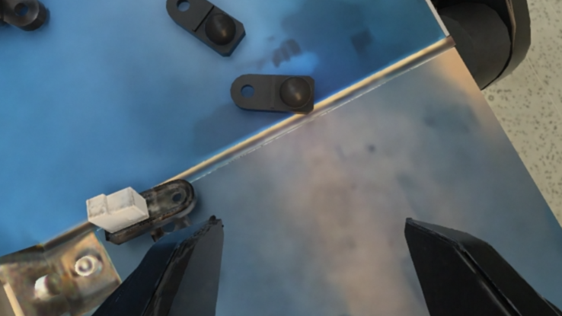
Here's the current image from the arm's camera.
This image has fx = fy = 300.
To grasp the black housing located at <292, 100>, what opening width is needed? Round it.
around 2 cm
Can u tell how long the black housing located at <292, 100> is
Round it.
around 4 cm
